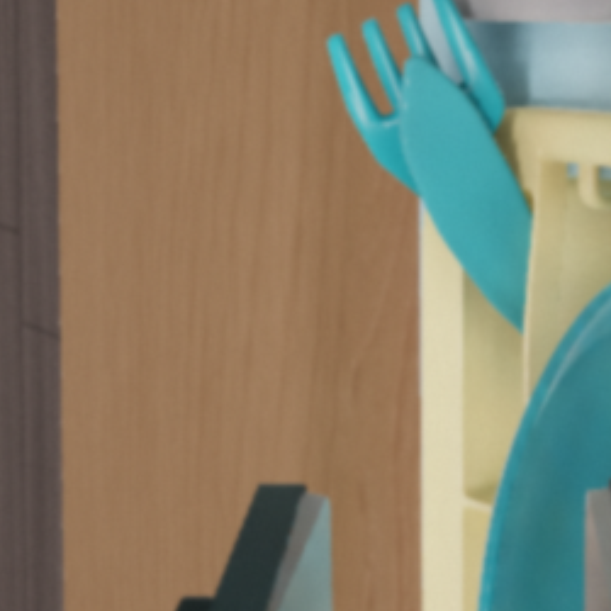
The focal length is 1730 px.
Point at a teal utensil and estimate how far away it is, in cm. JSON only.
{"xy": [461, 210], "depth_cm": 29.0}
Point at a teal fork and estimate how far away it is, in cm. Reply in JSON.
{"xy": [351, 83], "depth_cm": 28.6}
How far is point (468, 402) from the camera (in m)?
0.312
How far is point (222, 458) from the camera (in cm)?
57.0
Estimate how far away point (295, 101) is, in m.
0.519
